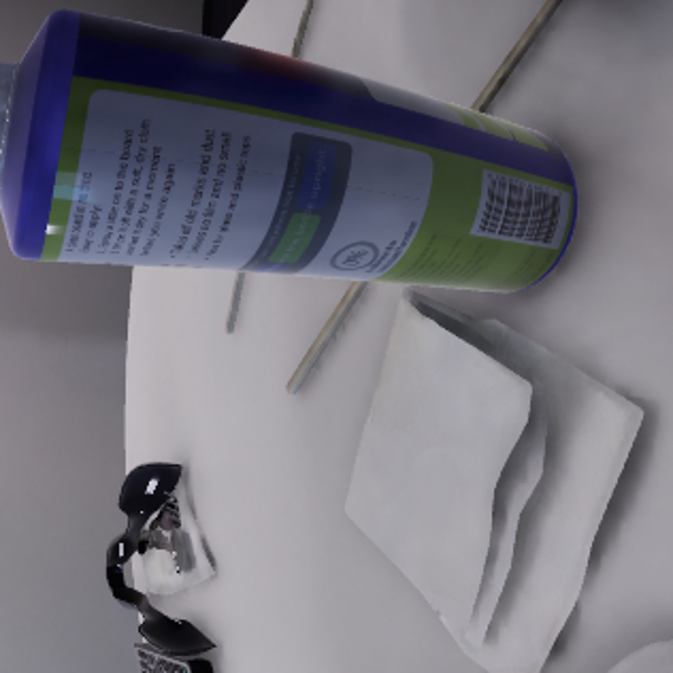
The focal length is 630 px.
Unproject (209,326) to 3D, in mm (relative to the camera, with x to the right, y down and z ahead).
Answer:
(-84, -6, 414)

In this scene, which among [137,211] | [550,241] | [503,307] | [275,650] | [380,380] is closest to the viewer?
[137,211]

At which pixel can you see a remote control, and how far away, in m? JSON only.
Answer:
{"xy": [156, 671], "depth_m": 0.497}

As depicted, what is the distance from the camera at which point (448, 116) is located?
14.1 cm

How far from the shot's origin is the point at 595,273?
0.160 meters

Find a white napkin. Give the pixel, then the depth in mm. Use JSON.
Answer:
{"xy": [505, 495], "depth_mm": 177}

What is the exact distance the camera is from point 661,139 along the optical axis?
141 millimetres

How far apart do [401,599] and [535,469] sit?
0.319 ft

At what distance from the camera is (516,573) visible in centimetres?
18.1

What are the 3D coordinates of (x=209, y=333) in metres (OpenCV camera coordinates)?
(-0.084, -0.002, 0.413)

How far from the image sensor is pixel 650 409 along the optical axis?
0.144m

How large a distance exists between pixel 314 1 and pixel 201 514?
0.340 metres

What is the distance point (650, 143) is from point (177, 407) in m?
0.403

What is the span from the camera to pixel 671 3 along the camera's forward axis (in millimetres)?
134

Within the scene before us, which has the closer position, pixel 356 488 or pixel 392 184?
pixel 392 184

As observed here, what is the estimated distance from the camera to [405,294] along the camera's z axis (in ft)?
0.755

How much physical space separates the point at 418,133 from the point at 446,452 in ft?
0.339

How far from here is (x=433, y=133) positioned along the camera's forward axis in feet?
0.442

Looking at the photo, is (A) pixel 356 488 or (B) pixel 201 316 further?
(B) pixel 201 316

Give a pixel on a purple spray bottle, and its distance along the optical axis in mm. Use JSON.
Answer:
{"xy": [384, 173], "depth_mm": 127}
